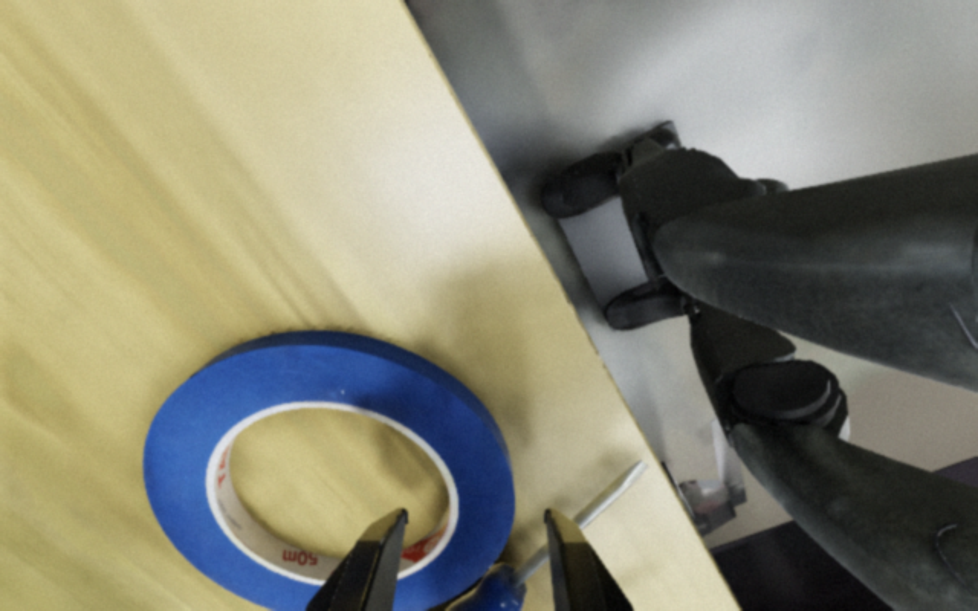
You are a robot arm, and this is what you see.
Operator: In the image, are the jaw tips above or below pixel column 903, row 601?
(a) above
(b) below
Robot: (a)
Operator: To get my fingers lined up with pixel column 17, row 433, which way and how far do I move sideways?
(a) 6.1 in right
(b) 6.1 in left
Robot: (b)
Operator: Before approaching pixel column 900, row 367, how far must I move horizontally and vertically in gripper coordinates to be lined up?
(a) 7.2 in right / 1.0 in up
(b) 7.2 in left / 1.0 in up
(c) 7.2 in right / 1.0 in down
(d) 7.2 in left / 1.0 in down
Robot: (a)
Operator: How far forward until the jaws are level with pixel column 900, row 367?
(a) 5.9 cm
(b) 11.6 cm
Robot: (a)
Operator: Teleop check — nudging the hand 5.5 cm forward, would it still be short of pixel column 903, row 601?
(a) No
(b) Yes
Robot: (b)
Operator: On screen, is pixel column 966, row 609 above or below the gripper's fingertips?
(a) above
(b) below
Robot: (b)
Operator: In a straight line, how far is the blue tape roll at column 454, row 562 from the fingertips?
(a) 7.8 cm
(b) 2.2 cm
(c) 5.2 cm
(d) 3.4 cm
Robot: (d)
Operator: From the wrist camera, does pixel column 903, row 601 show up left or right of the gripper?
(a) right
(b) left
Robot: (a)
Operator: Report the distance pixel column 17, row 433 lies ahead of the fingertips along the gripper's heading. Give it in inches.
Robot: 0.5 in.
